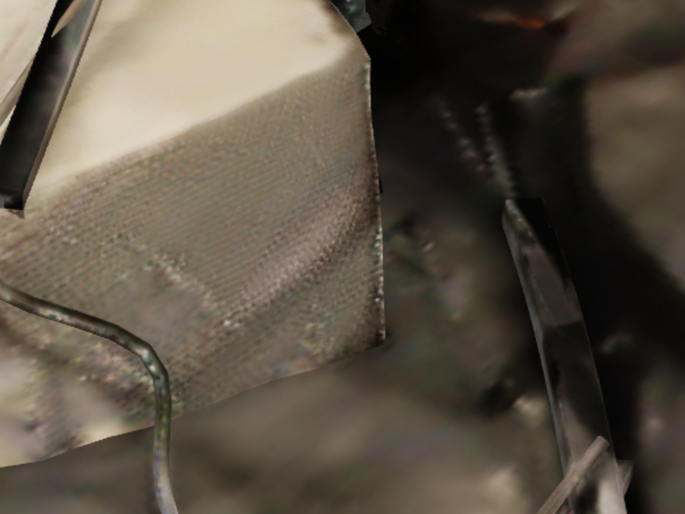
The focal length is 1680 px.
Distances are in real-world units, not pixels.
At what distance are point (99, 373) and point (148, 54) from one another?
0.14 meters

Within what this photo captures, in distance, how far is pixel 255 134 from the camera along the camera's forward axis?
2.200 feet

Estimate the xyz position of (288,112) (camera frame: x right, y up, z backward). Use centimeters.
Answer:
(-2.2, 5.8, -67.2)

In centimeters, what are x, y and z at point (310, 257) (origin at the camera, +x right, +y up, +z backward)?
(-1.4, 0.0, -71.7)

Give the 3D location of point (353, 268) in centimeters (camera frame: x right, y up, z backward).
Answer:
(0.4, -0.5, -73.1)

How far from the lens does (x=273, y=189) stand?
2.262 ft

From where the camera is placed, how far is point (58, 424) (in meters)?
0.72

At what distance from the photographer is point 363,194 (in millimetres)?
711

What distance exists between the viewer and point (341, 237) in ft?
2.36

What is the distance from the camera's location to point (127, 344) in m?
0.66

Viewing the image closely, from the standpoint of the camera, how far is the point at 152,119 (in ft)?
2.17

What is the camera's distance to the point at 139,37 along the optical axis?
27.30 inches

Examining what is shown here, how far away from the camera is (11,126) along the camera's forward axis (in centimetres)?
64.5
